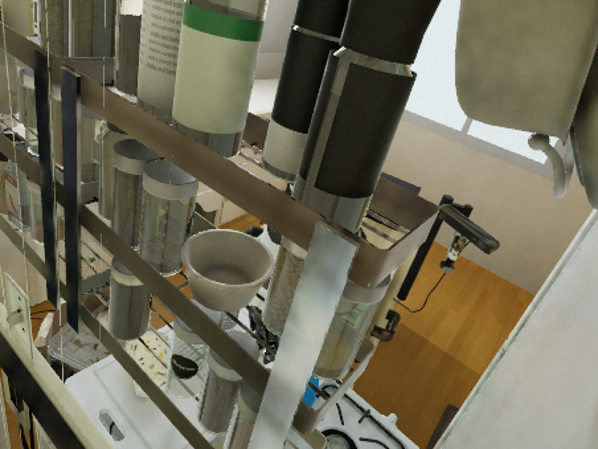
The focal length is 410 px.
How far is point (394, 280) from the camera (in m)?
1.584
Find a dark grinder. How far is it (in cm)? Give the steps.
Location: (372, 60)
Edge pixels: (326, 63), (409, 93)
Size in pixels = sqrt((409 - 326)^2 + (93 - 63)^2) = 88 px
True size: about 4.3 cm
Depth = focal length * true size / size in pixels = 410 * 4.3 / 88 = 20.0 cm
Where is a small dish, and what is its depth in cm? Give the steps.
Location: (222, 266)
Edge pixels: (188, 239), (256, 292)
Size in pixels = sqrt((256 - 188)^2 + (292 - 239)^2) = 86 px
True size: about 7.3 cm
Depth = focal length * true size / size in pixels = 410 * 7.3 / 86 = 34.8 cm
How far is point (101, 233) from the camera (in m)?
0.377
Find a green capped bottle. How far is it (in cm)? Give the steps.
Location: (214, 98)
Edge pixels: (180, 34), (259, 50)
Size in pixels = sqrt((259 - 180)^2 + (50 - 34)^2) = 81 px
True size: about 4.9 cm
Depth = focal length * true size / size in pixels = 410 * 4.9 / 81 = 24.8 cm
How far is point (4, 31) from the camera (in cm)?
39.3
